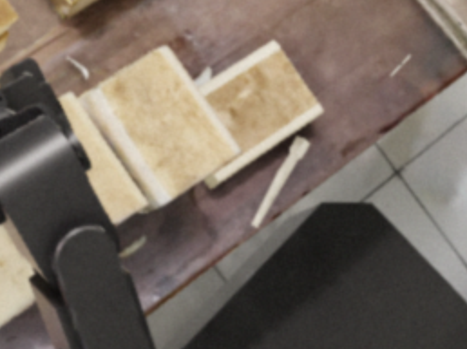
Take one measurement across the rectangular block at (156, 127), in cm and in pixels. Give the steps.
Actual span ≈ 12.5 cm
Edge pixels: (119, 71), (194, 184)
Apparent span = √((194 - 119)² + (184 - 71)²) = 136 px
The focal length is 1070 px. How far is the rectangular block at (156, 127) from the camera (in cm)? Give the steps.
Distance from the camera = focal length · actual span / apparent span = 1070 · 12.5 / 136 = 98.3 cm
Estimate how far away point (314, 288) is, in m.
1.740
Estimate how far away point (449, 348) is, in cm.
179.1
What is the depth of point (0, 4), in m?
1.020
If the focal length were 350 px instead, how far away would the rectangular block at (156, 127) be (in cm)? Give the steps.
Distance from the camera = focal length · actual span / apparent span = 350 · 12.5 / 136 = 32.2 cm
